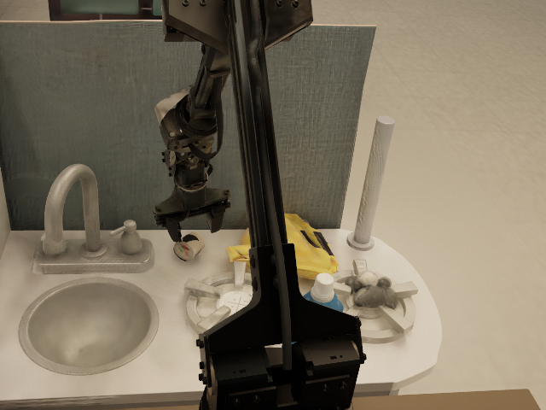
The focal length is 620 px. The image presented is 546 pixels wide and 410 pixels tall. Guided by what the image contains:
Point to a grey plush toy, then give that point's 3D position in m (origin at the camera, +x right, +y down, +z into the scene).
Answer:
(373,292), at (0.125, 0.109, 0.775)

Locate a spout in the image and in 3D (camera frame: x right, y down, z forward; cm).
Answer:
(55,208), at (-24.3, 0.4, 69.4)

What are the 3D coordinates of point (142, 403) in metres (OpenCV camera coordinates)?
(-0.144, 0.220, 0.687)

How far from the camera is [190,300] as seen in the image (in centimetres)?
77.5

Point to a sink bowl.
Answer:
(74, 337)

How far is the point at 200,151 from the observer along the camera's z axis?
0.637 metres

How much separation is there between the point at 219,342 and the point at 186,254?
48.1 centimetres

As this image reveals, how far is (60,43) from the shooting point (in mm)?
735

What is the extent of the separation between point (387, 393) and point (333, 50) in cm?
42.8

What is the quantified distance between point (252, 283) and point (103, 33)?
470 millimetres

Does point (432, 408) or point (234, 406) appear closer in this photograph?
point (234, 406)

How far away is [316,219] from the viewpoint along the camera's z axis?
3.080ft

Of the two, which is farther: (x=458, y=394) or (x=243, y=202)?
(x=243, y=202)

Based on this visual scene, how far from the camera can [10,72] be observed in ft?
2.446

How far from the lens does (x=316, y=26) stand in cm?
76.8

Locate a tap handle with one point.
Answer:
(126, 243)

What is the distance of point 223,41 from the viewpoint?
416 millimetres

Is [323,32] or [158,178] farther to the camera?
[158,178]

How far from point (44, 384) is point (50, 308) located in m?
0.132

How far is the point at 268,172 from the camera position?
0.393 meters

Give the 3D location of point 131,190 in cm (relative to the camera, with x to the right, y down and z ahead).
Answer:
(-19.7, -2.1, 86.2)
